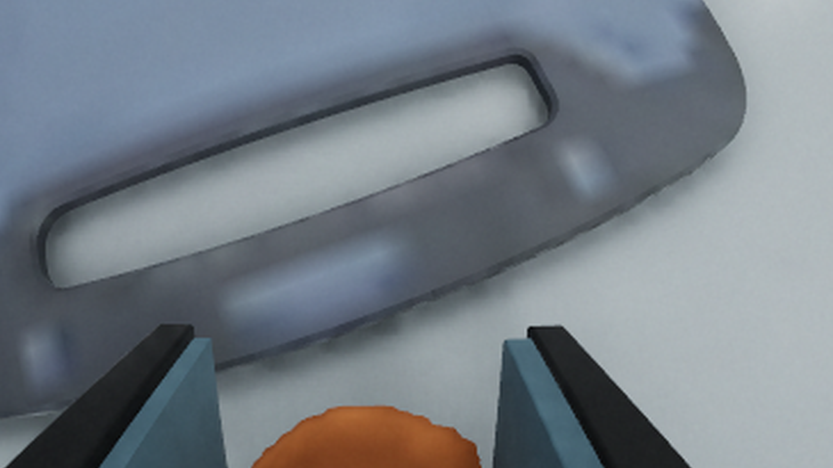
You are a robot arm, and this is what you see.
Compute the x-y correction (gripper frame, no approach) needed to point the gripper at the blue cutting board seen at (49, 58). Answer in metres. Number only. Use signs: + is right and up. -0.081, 0.054
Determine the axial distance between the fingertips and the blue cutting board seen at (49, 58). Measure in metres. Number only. 0.077
